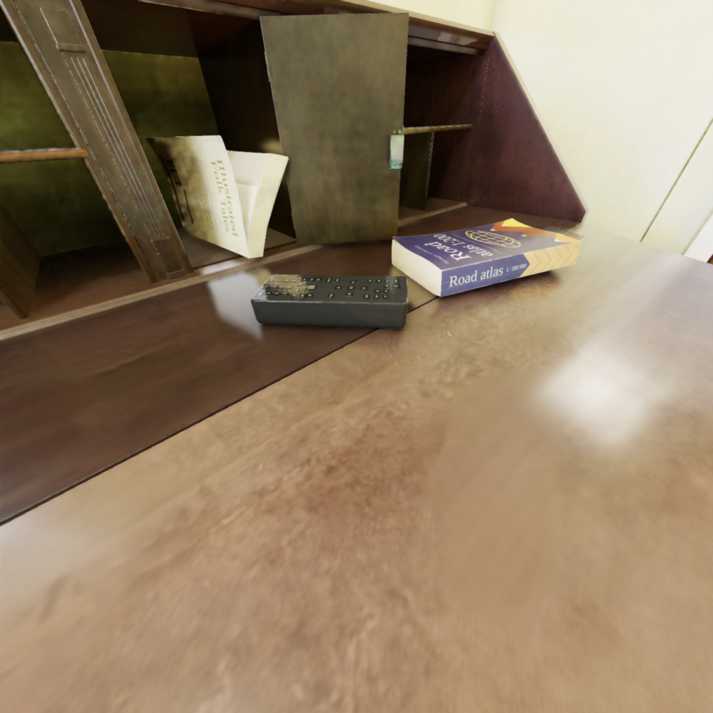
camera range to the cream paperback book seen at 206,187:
361mm
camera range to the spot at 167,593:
116mm
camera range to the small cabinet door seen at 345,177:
368mm
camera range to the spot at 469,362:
221mm
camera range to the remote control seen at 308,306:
236mm
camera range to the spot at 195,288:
324mm
